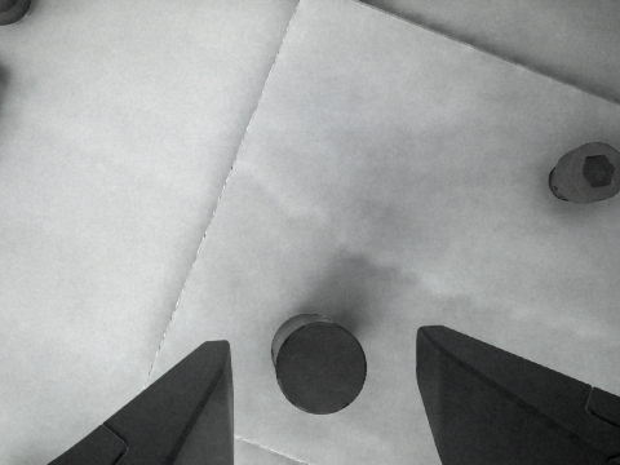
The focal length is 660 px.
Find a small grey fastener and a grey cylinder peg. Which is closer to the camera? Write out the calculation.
Small grey fastener: pixel (587, 164), depth: about 14.6 cm
Grey cylinder peg: pixel (331, 357), depth: about 11.4 cm
Compare the depths: 11.4 < 14.6
Answer: grey cylinder peg
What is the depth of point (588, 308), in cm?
15.4
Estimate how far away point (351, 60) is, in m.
0.16
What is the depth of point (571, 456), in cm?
6.5
